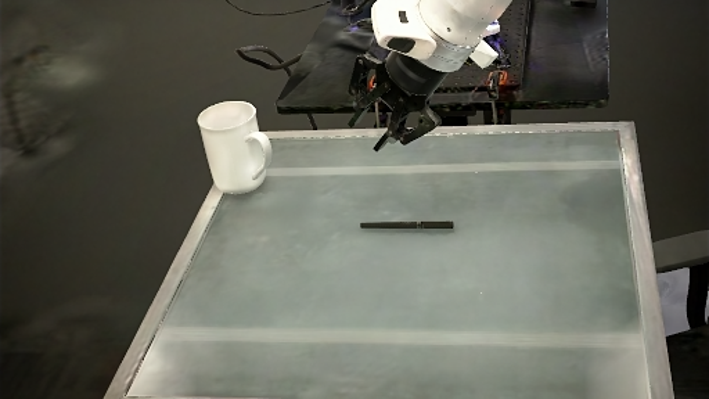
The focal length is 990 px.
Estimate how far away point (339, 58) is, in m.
1.959
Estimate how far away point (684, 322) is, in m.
2.618
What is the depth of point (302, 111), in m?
1.810
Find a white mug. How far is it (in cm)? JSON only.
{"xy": [234, 164], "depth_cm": 149.8}
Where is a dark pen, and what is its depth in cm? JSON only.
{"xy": [377, 223], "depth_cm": 141.4}
